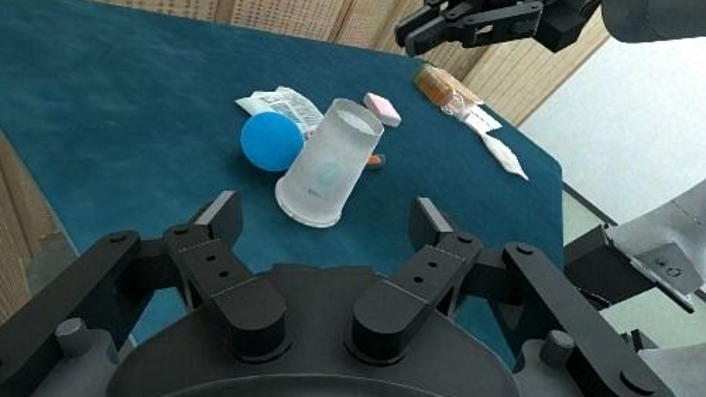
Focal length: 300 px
Question: Along whichever side is longest, how long is the white container at column 333, row 153? Give it in centimeters. Digits only.
Answer: 12.4

Question: Estimate the white container at column 333, row 153's real width, not how big it looks in the image. Give it in centimeters. Digits only.
Answer: 5.8

Question: how far apart the blue ball at column 280, row 136 and the white container at column 333, row 153
Give it in centimeters. Digits only.
Answer: 6.2

